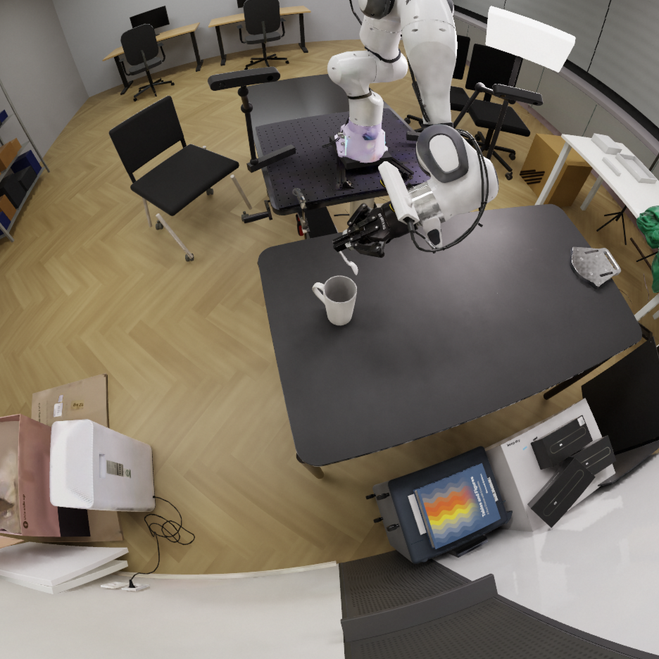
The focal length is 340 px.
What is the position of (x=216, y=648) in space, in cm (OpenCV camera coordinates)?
(-22.8, 66.0, 46.0)

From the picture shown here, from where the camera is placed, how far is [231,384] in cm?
164.7

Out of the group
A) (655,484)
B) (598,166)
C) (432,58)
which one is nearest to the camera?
(432,58)

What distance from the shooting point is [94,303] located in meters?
1.90

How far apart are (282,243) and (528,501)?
187.2 cm

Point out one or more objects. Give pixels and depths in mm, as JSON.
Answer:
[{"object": "black box", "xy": [545, 507], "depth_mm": 775}, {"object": "book", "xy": [448, 496], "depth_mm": 917}, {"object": "white mug", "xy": [340, 286], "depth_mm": 898}, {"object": "air purifier", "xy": [127, 476], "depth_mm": 1179}, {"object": "metal mounting plate", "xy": [582, 263], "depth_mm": 1025}]

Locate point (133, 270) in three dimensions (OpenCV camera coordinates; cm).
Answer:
(-131.9, -39.4, 201.6)

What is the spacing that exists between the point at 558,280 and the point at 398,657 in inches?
46.32

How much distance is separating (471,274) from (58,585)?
5.979 ft

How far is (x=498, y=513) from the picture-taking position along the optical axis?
0.89 m

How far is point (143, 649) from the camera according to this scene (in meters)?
0.41

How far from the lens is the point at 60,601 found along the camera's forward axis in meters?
0.59

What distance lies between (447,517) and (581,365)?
0.62m

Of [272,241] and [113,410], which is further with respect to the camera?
[272,241]

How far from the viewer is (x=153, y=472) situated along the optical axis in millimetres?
1420

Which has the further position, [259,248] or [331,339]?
[259,248]

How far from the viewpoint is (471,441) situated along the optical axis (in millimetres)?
1487

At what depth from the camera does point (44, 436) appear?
1.15 metres
